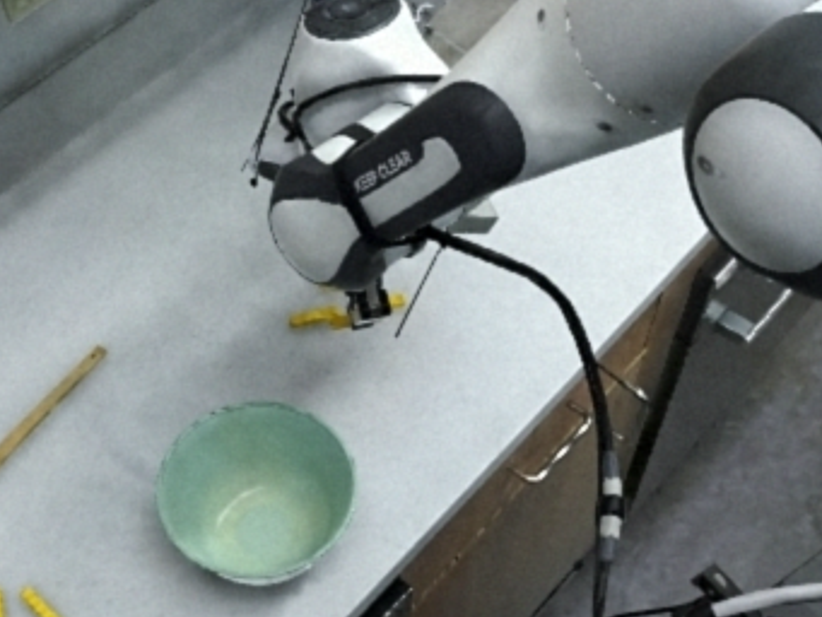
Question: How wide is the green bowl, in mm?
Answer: around 167 mm

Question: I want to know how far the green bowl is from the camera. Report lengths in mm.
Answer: around 1045 mm

